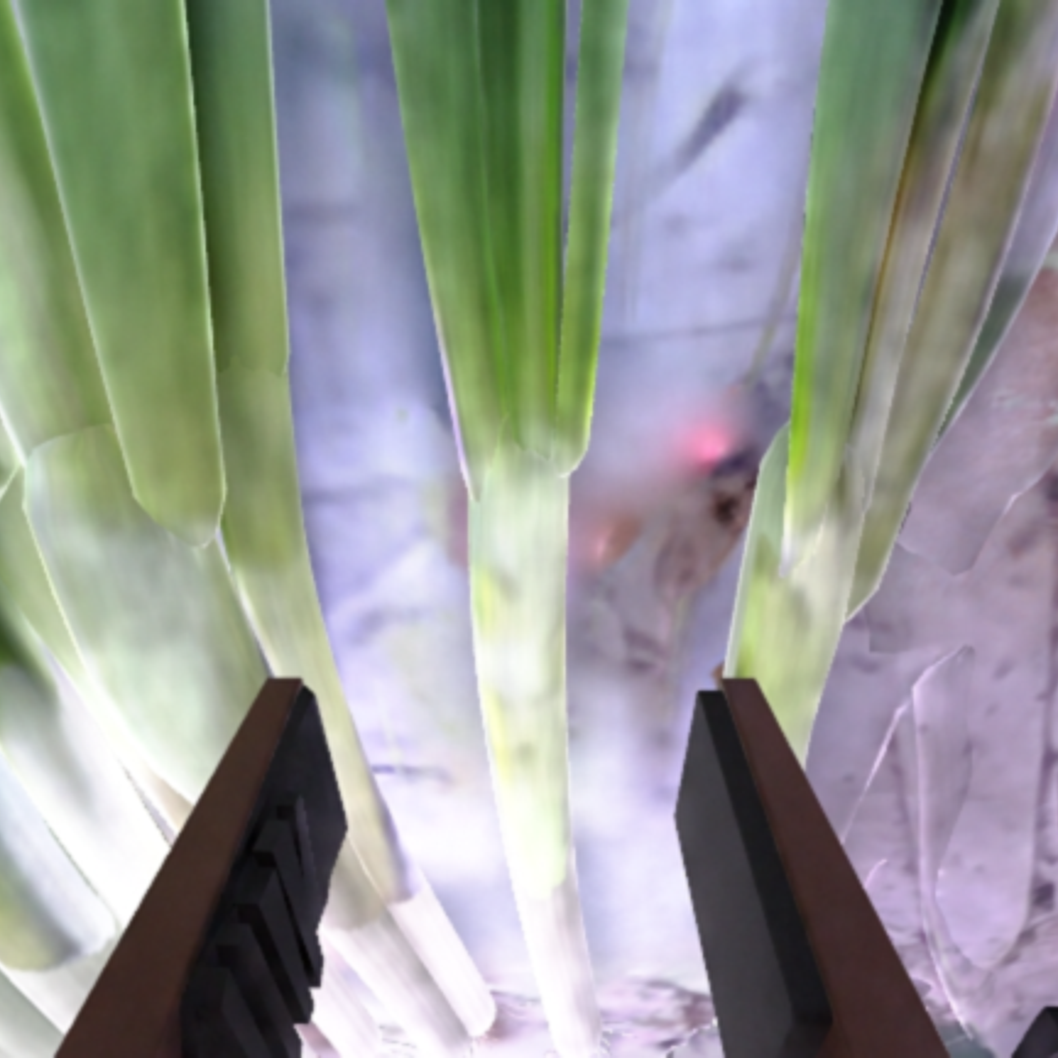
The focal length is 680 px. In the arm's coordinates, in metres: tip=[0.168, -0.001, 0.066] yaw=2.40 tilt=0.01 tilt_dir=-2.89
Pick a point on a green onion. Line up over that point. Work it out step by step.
Green onion: pixel (500, 339)
Spot straight below the gripper: (514, 501)
Offset right in the picture ≈ -0.002 m
Offset up in the picture ≈ 0.035 m
Picture right, in the arm's axes = (cos(yaw), sin(yaw)) = (cos(2.40), sin(2.40)) = (-0.737, 0.675)
Picture up, in the arm's axes = (-sin(yaw), cos(yaw)) = (-0.675, -0.737)
Move = offset right × picture right + offset up × picture up = -0.002 × (-0.737, 0.675) + 0.035 × (-0.675, -0.737) = (-0.022, -0.027) m
New position = tip + move = (0.168, -0.001) + (-0.022, -0.027) = (0.146, -0.028) m
Length of the move = √((-0.022)² + (-0.027)²) = 0.035 m
Lined up already (within 0.02 m)? 0.035 ≥ 0.02, so no
